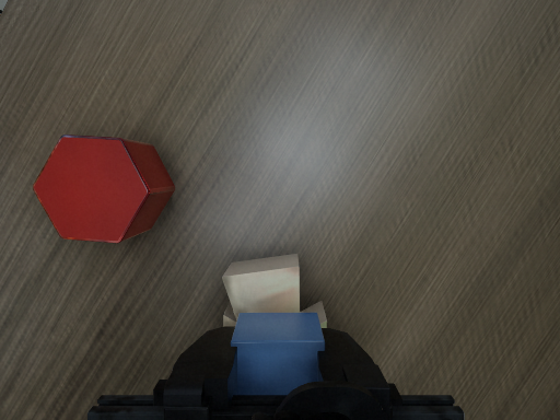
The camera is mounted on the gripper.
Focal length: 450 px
Depth estimate for pixel 182,280, please.
(A) 14.6 inches
(B) 8.4 inches
B
Could you estimate how far pixel 200,112 is from the camera?
(A) 8.2 inches
(B) 4.5 inches
A
Of the red hexagonal block at 102,183 and pixel 325,228, which sits deeper in the scene?
(A) pixel 325,228
(B) the red hexagonal block at 102,183
A
I'd like the distance from the camera to pixel 526,95.
(A) 8.1 inches
(B) 3.7 inches
A
